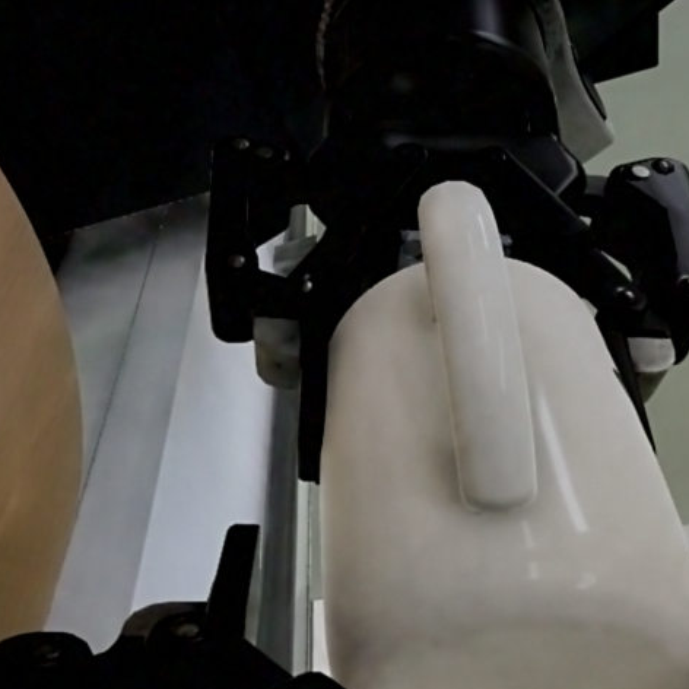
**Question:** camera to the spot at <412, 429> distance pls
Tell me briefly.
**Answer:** Roughly 14.7 cm from the viewpoint.

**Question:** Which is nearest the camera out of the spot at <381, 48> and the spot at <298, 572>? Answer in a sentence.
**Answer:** The spot at <381, 48> is nearer.

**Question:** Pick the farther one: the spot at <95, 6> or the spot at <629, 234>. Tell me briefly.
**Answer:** The spot at <95, 6>.

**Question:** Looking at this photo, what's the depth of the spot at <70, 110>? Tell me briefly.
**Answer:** About 102.1 cm from the camera.

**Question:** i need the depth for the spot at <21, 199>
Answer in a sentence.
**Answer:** I'd estimate 110.9 cm.

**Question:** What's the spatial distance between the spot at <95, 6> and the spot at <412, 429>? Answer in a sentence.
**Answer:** The distance is about 93.8 cm.

